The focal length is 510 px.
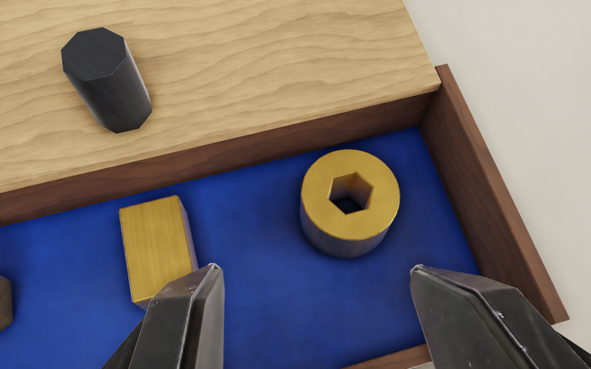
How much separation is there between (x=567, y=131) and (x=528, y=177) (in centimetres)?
2.4

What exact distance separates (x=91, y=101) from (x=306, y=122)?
55mm

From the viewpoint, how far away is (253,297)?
0.14 meters

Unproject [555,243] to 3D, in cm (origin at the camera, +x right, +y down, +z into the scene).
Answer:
(7.9, 1.8, 15.6)

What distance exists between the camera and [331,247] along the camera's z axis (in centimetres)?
13.8

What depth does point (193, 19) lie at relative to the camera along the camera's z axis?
0.482ft

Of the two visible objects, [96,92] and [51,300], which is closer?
[96,92]

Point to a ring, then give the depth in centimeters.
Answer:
(341, 229), 13.0 centimeters

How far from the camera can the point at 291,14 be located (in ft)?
0.49

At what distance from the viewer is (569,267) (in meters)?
0.15

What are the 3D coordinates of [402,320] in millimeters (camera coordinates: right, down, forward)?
(29, 37, 138)

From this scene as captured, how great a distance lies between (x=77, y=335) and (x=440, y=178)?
4.38 inches

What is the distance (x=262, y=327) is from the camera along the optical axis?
0.14 metres

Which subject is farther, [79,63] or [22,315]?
[22,315]

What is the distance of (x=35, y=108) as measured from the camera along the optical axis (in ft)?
0.44

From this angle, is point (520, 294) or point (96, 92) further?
point (96, 92)

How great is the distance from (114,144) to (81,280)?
40mm

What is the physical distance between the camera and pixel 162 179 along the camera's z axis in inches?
5.88
